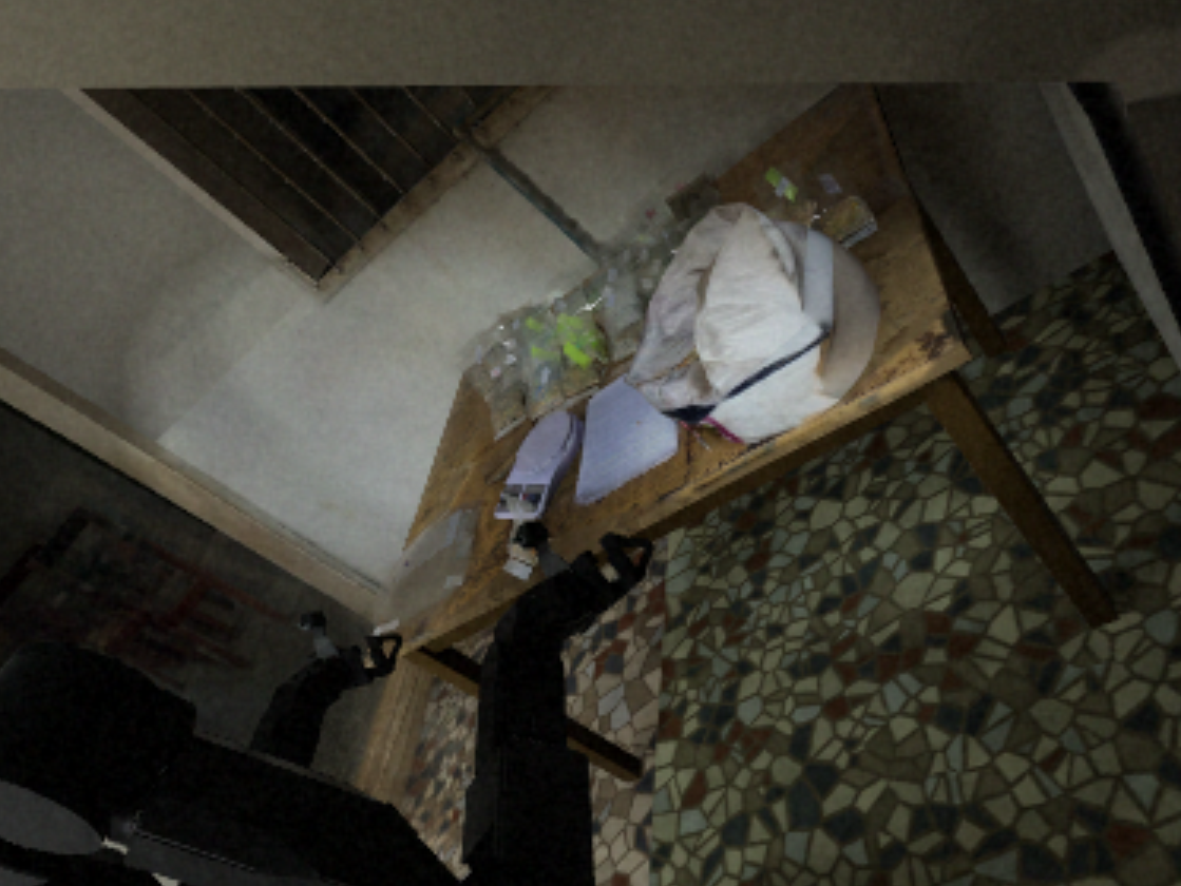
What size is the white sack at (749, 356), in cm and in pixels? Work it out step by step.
Real size ≈ 30.2 cm
Edge pixels: (721, 433), (799, 225)
Size in the image = √((799 − 721)² + (433 − 225)²) = 222 px
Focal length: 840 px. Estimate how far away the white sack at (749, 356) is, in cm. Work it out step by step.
Distance = focal length × real size / size in the image = 840 × 30.2 / 222 = 114.3 cm
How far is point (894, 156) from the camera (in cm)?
139.6
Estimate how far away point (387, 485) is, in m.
2.75
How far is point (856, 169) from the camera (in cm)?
145.6
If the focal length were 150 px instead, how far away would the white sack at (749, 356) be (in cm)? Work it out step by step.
Distance = focal length × real size / size in the image = 150 × 30.2 / 222 = 20.4 cm
